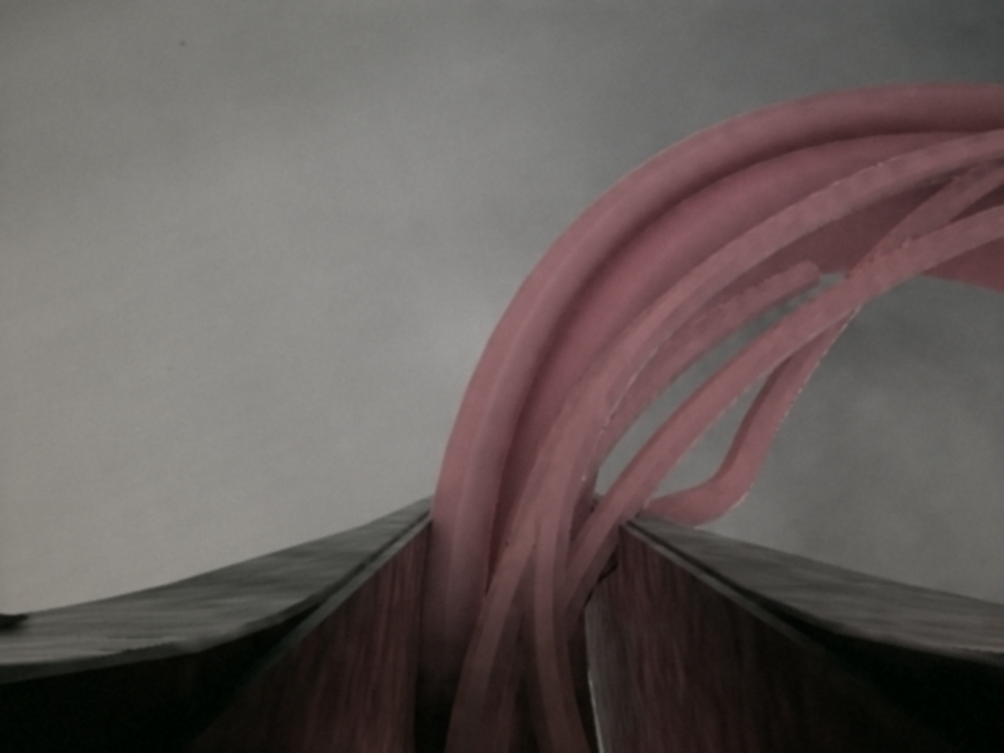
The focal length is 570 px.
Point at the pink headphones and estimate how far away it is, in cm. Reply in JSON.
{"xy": [531, 578], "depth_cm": 5.5}
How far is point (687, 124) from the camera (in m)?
0.21
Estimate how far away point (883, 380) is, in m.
0.18
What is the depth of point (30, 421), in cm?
18.4
